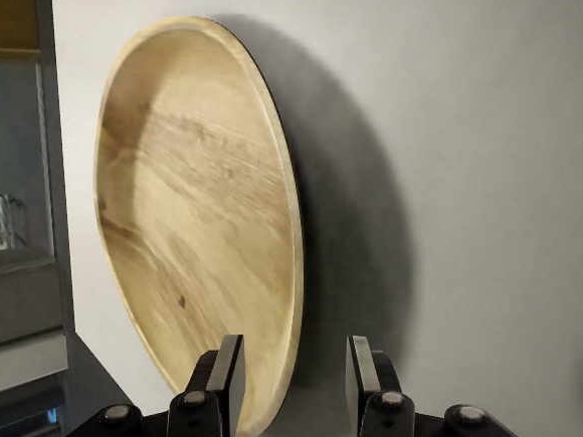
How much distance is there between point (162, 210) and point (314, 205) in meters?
0.161

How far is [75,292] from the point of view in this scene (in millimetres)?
585

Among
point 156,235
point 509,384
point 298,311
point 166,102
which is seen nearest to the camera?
point 509,384

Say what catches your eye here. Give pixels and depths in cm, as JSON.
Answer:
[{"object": "beige wood-grained plate", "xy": [189, 186], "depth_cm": 33.8}]

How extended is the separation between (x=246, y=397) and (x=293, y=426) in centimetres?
3.2

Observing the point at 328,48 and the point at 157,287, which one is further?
the point at 157,287

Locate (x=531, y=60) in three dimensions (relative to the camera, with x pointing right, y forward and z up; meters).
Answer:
(0.077, 0.161, 0.051)

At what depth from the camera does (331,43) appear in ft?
0.743

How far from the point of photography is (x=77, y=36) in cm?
46.1

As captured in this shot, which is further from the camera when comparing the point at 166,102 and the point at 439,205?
the point at 166,102

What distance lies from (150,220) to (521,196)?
287mm

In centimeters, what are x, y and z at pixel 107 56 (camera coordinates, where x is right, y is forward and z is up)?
(-15.2, 41.8, 13.3)

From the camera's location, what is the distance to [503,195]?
176 millimetres

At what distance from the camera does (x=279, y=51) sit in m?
0.254

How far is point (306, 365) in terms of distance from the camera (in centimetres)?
27.6

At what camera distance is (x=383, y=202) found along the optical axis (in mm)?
217

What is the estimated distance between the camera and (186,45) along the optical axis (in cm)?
29.6

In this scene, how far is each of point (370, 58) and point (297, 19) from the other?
0.051m
